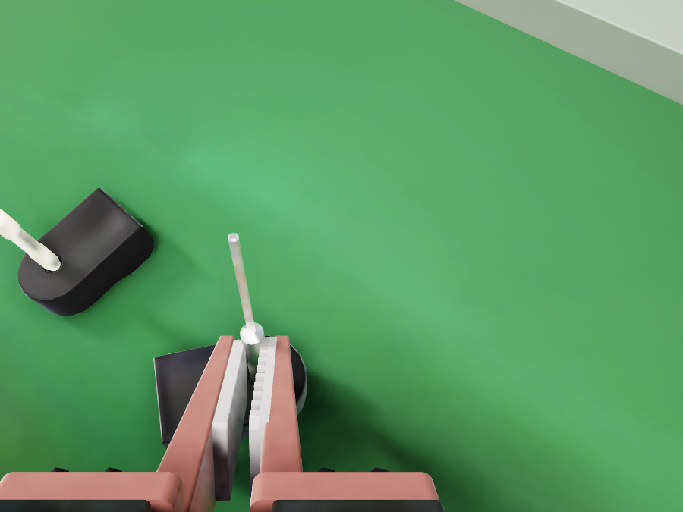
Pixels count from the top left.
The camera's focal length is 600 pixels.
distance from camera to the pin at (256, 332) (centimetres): 14.9
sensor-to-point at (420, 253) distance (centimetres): 22.4
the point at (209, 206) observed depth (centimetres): 23.6
